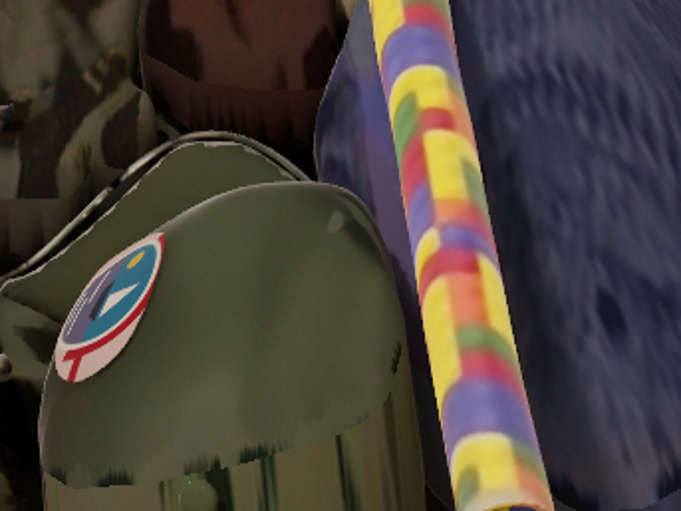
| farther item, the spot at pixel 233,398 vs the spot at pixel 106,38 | The spot at pixel 106,38 |
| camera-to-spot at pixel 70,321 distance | 104 centimeters |
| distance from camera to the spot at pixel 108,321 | 101 centimeters |
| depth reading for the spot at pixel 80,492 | 97 centimeters |
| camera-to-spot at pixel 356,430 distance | 96 centimeters |
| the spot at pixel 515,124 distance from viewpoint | 107 centimeters |
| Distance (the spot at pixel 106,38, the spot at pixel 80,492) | 26 centimeters |
